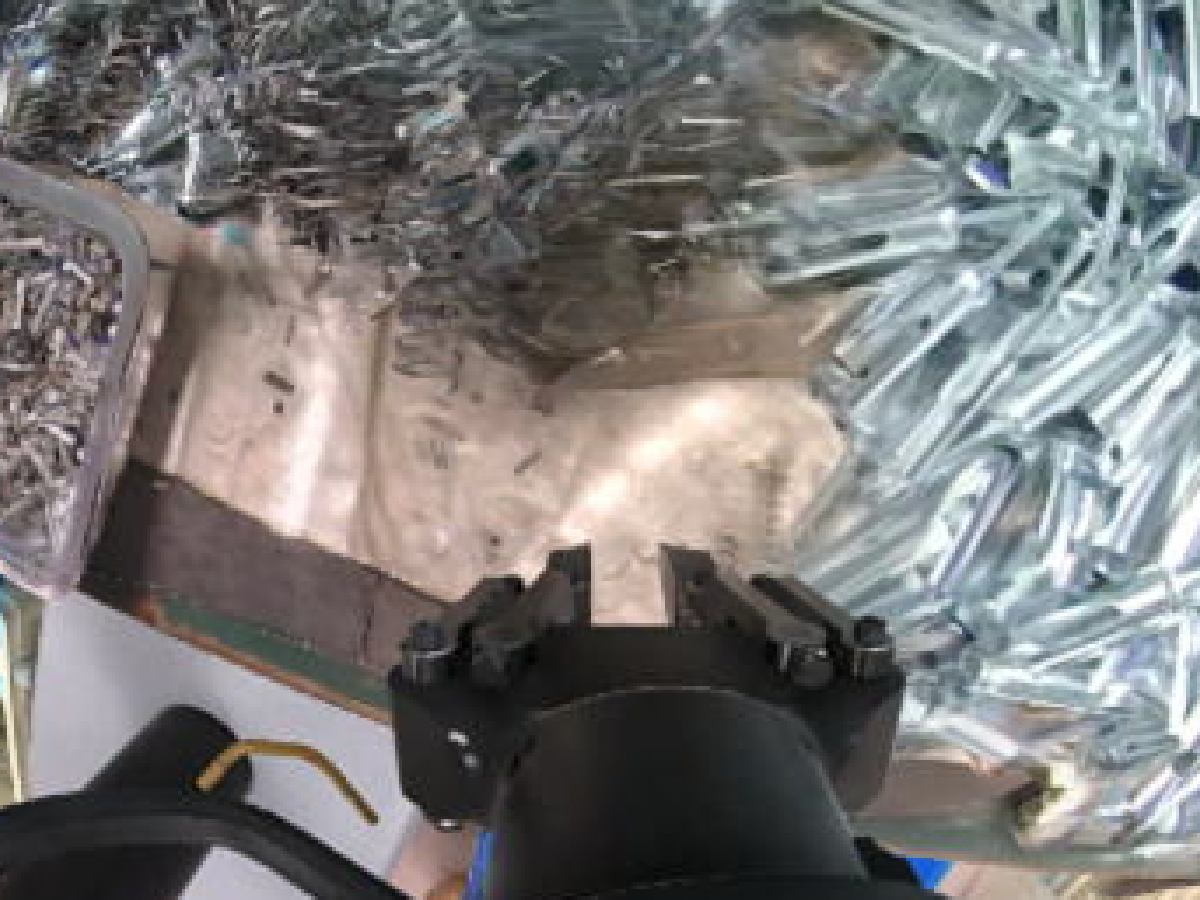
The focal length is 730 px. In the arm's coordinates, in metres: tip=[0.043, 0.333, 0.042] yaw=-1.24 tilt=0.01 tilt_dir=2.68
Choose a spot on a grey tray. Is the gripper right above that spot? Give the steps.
Grey tray: pixel (61, 562)
Where the gripper would land: (620, 513)
Error right in the image ≈ -0.245 m
Error up in the image ≈ -0.020 m
Image right, in the arm's axes = (cos(yaw), sin(yaw)) = (cos(-1.24), sin(-1.24)) = (0.325, -0.946)
Image up, in the arm's axes = (-sin(yaw), cos(yaw)) = (0.946, 0.325)
Move = error right × image right + error up × image up = -0.245 × (0.325, -0.946) + (-0.020) × (0.946, 0.325) = (-0.099, 0.225) m
Goal = tip + move = (0.043, 0.333) + (-0.099, 0.225) = (-0.056, 0.558) m
Distance to move = √((-0.099)² + 0.225²) = 0.246 m
Lined up (within 0.02 m)? 0.246 ≥ 0.02, so no
